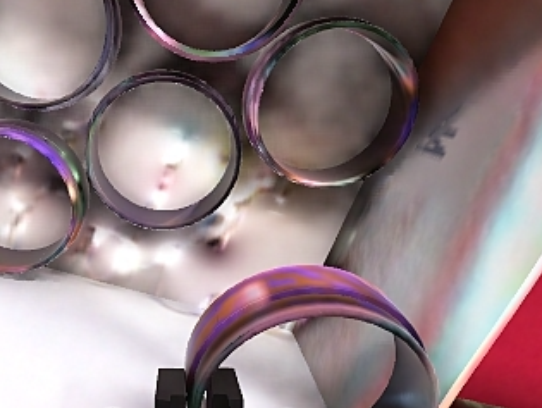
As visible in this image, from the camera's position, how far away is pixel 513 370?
303 mm

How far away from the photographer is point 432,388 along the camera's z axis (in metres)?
0.14

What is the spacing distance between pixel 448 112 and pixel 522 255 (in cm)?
7.1

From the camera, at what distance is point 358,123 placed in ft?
0.74

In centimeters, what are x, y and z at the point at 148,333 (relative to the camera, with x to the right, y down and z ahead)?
(-6.1, 6.1, 19.9)

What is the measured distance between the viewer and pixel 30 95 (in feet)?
0.61

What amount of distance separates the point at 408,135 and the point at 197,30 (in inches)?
4.05

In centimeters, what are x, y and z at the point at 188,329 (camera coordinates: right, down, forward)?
(-4.6, 6.3, 21.6)

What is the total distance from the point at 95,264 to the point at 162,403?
0.13 metres

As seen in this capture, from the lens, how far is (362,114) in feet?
0.74

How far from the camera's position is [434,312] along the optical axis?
16.4cm

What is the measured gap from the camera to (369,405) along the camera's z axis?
7.01 inches

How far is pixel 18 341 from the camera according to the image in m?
0.16

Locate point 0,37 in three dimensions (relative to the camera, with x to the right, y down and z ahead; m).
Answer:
(-0.123, -0.076, 0.174)

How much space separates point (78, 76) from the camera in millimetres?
188
